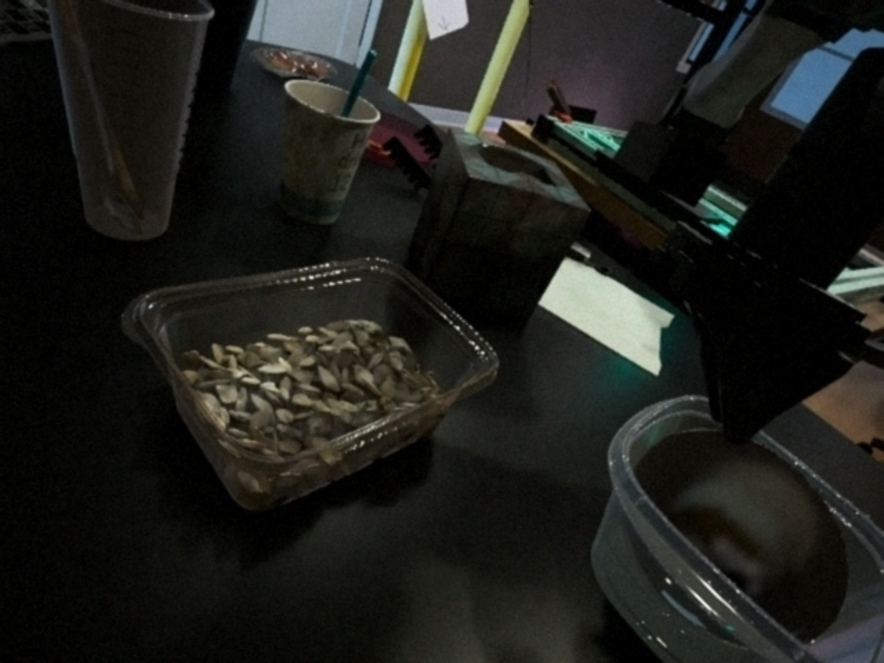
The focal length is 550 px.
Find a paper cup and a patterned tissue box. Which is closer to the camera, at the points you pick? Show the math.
Paper cup: pixel (316, 195), depth ≈ 52.8 cm
Patterned tissue box: pixel (475, 250), depth ≈ 46.3 cm
Depths: 46.3 < 52.8
Answer: patterned tissue box
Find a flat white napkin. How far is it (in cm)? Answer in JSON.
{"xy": [602, 307], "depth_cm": 62.8}
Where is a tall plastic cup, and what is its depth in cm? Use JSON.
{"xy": [123, 107], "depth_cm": 35.5}
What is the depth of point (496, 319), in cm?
51.5
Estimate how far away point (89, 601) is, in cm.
23.3
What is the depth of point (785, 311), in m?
0.288
